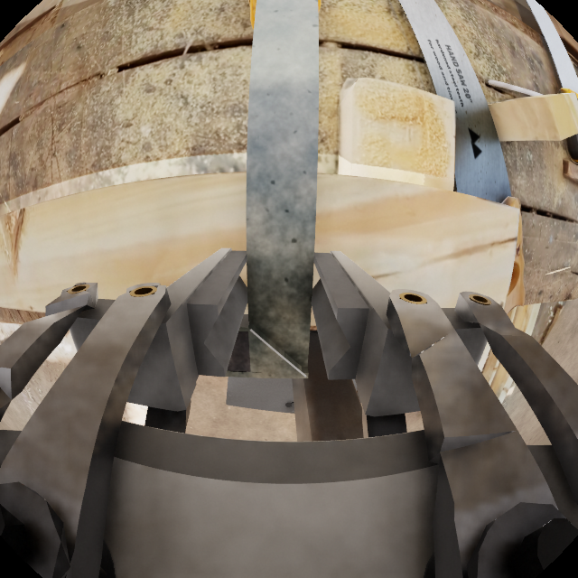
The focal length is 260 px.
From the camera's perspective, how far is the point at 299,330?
0.116 meters

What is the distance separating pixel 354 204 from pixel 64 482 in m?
0.159

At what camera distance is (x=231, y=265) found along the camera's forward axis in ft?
0.289

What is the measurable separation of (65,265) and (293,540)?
230 millimetres

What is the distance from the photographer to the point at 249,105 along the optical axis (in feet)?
0.276

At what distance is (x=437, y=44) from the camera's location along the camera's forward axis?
152mm

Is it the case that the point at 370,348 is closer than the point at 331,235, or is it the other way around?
the point at 370,348

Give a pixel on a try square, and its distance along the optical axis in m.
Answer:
(295, 76), 0.080 m

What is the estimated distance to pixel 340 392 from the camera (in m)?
0.606

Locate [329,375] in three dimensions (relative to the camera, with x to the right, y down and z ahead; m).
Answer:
(0.010, 0.022, 0.065)

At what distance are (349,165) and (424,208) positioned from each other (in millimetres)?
73

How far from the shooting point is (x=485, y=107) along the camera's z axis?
0.181 m

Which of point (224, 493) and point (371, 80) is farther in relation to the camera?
point (371, 80)

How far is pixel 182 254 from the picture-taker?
0.155 metres

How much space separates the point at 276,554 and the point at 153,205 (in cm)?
17.0

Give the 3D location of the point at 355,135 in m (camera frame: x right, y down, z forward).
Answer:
(0.050, -0.117, 0.171)

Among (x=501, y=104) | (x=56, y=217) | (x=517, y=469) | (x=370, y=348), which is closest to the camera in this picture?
(x=517, y=469)

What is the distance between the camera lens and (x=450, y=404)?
0.072 feet
